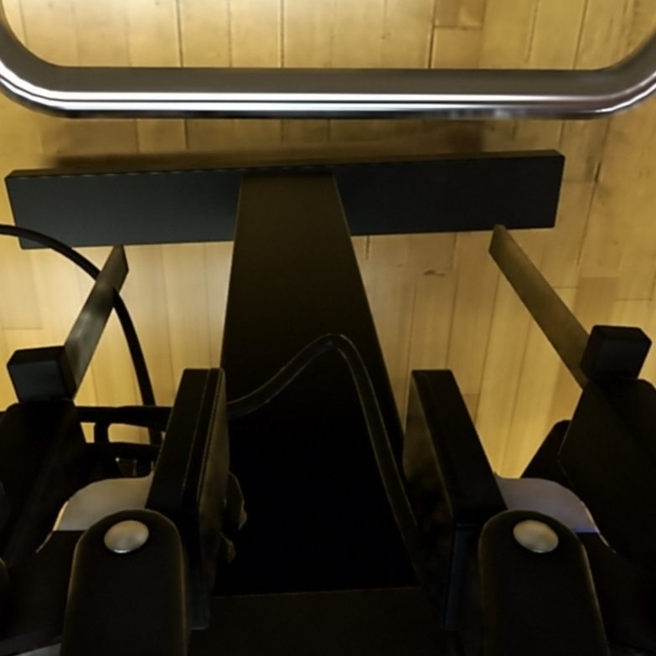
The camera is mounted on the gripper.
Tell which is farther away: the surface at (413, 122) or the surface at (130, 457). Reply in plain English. The surface at (413, 122) is further.
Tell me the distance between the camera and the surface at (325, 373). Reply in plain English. 41.3cm or so.
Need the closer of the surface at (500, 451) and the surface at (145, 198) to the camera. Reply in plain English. The surface at (145, 198).
